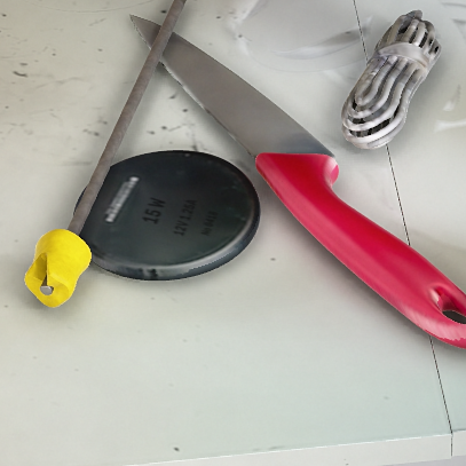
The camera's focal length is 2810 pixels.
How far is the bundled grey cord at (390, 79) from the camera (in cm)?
135.3
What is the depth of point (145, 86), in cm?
135.6
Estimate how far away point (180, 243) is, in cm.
127.2
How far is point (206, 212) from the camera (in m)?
1.287
